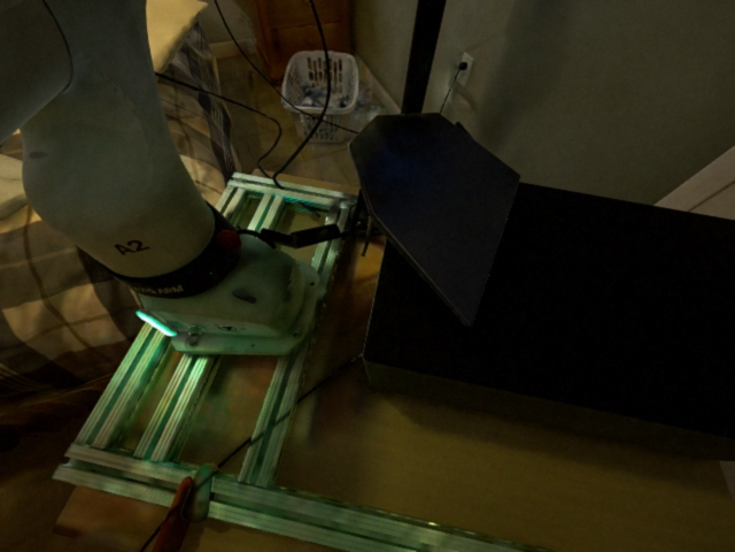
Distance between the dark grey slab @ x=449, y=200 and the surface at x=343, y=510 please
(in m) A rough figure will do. About 0.36 metres.
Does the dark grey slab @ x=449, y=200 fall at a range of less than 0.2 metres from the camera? No.
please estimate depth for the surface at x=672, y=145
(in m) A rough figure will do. About 0.73 metres.
